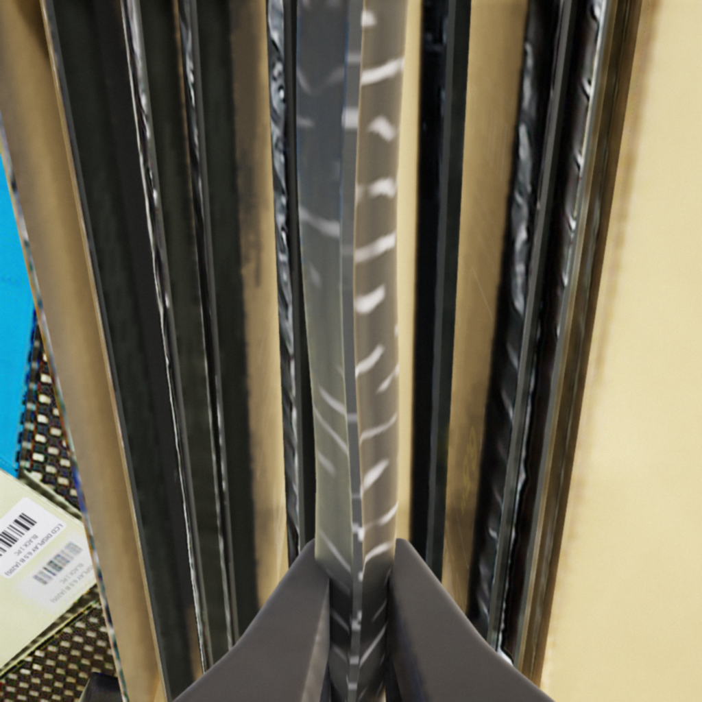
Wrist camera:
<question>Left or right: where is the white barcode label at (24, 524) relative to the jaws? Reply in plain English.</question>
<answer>Left, no doubt.</answer>
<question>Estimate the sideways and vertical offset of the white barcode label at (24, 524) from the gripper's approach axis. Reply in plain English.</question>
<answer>Go 11.5 centimetres left and 9.7 centimetres down.</answer>
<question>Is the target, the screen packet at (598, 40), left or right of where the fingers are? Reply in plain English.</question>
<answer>Right, no doubt.</answer>
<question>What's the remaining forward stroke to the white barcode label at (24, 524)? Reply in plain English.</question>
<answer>13.6 centimetres or so.</answer>
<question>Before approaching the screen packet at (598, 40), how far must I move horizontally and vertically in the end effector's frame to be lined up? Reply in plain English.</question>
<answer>Go 3.4 centimetres right and 6.8 centimetres up.</answer>
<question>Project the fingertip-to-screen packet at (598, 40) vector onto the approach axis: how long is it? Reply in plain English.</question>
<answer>Roughly 3.3 centimetres ahead of the tips.</answer>
